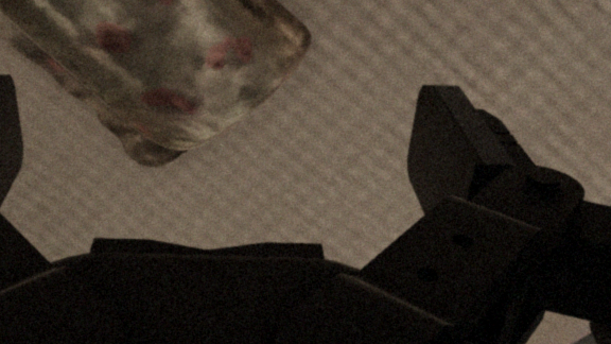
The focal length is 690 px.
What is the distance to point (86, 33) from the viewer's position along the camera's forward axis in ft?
0.86

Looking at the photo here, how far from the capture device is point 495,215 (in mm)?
92

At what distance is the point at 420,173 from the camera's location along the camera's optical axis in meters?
0.15

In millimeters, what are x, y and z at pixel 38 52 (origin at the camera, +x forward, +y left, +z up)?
(294, 117, 53)

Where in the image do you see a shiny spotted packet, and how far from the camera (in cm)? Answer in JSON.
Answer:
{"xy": [149, 43], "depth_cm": 26.5}

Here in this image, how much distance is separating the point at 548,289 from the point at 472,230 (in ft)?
0.10

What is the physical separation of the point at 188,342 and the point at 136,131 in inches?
9.99

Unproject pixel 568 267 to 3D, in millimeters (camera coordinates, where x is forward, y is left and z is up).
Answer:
(110, -39, -14)

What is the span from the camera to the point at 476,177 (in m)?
0.12

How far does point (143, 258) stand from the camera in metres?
0.09

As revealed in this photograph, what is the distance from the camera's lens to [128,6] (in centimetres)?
25.8

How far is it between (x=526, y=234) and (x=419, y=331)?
0.03m

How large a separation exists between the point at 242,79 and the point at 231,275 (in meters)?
0.20

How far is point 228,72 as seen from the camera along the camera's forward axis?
0.28 meters

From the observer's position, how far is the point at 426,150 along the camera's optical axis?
0.14 metres
